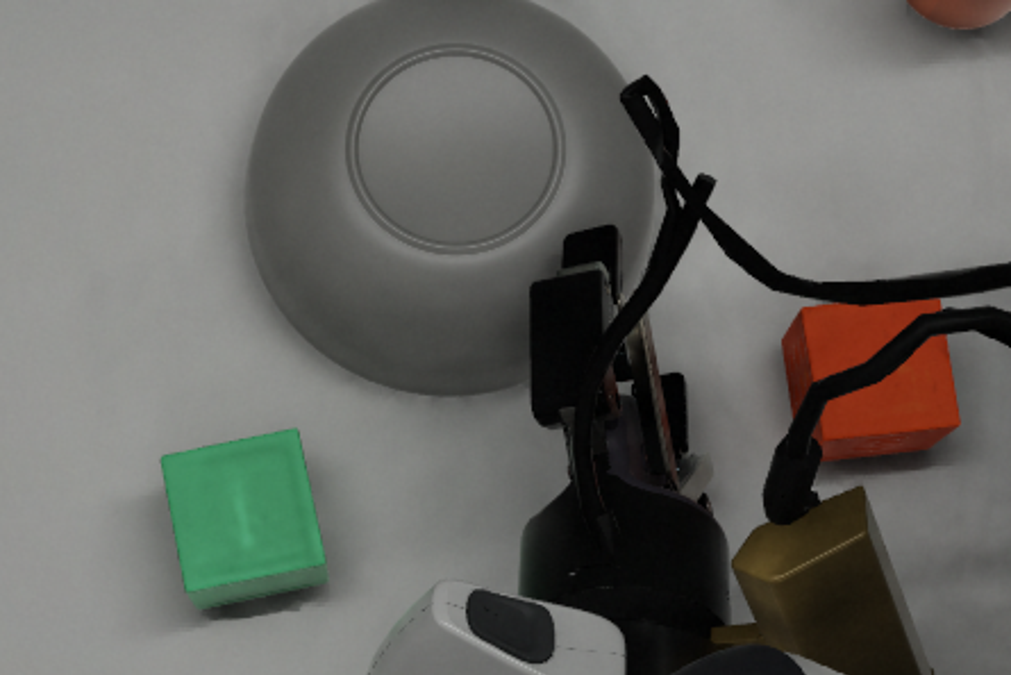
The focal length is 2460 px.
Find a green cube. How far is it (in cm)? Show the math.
Pixel: (219, 492)
Edge pixels: (175, 533), (315, 504)
Size in the image = sqrt((315 - 175)**2 + (533 - 504)**2) = 143 px
Actual size ~ 5.5 cm
Depth = focal length * actual size / size in the image = 2460 * 5.5 / 143 = 94.6 cm
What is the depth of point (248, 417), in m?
1.006
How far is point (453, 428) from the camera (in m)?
1.006
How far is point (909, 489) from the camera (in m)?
1.003
